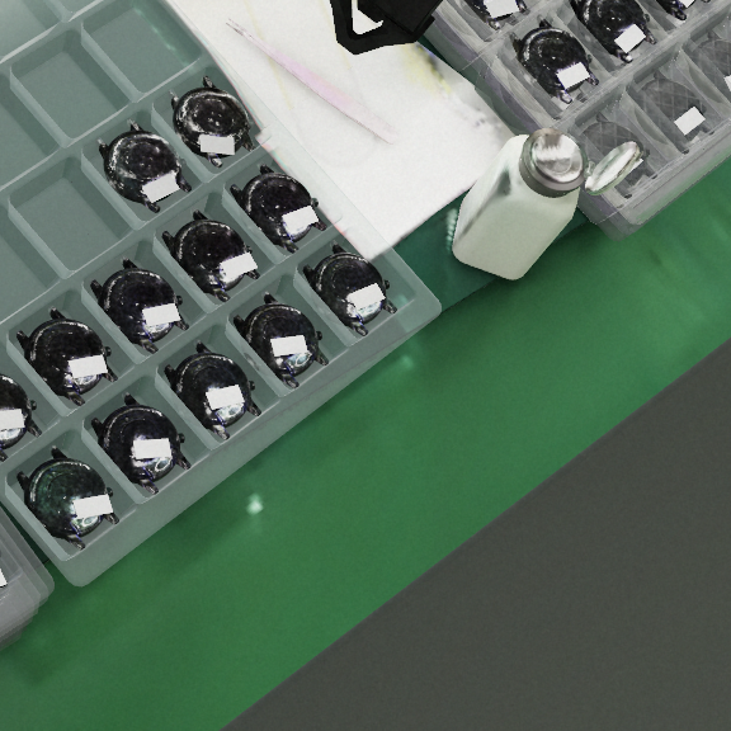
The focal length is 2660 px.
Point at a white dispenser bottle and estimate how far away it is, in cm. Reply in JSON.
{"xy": [487, 217], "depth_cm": 151.6}
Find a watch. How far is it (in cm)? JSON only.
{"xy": [154, 447], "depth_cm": 143.1}
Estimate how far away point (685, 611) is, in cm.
55.0
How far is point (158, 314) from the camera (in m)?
1.466
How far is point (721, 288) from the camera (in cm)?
162.1
